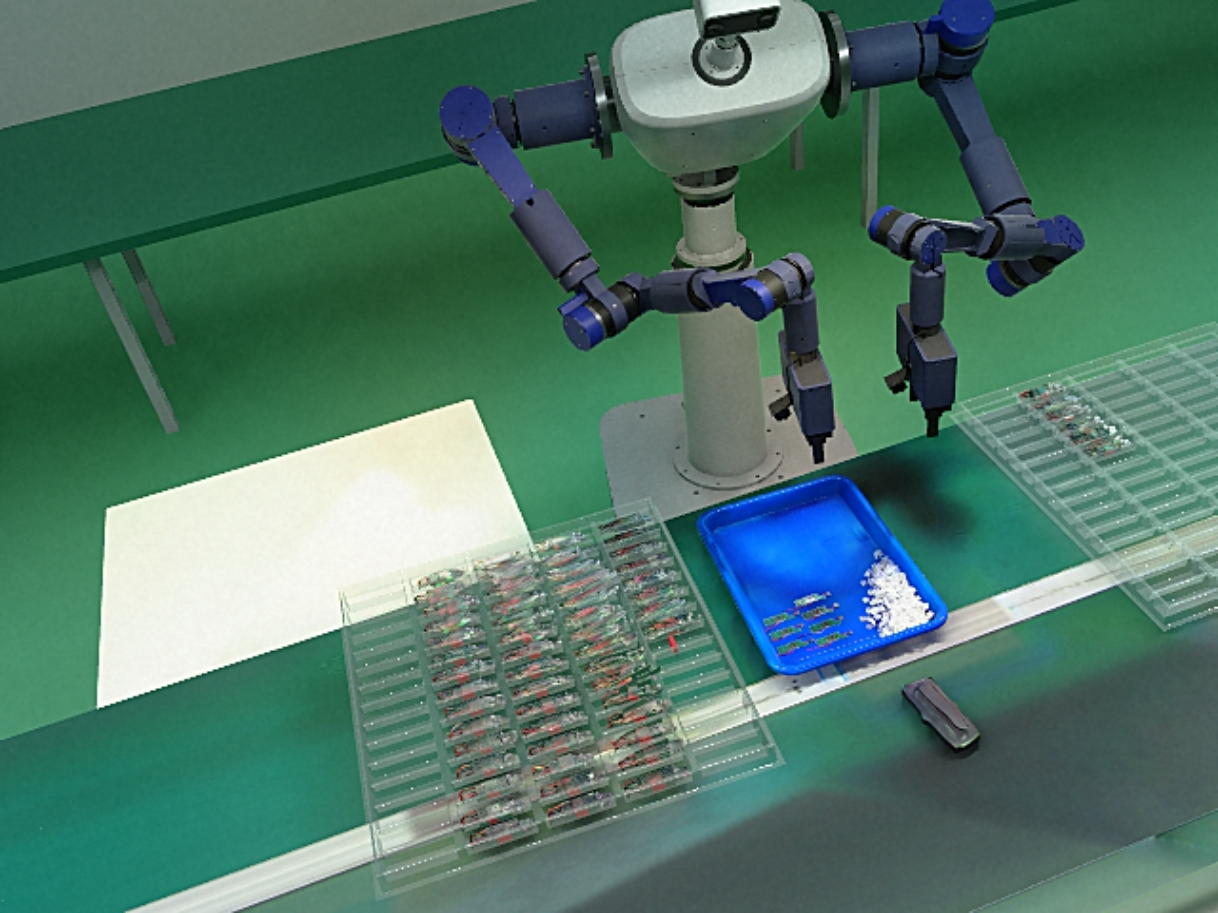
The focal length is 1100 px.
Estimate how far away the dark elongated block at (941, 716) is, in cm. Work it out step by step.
Actual size ~ 10.5 cm
Edges: (911, 683), (970, 747)
Size in pixels = sqrt((970 - 911)**2 + (747 - 683)**2) = 87 px
Distance from the camera = focal length * actual size / size in pixels = 1100 * 10.5 / 87 = 132.8 cm
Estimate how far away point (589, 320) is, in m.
1.660
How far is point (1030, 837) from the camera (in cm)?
122.8
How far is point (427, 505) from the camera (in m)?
1.840
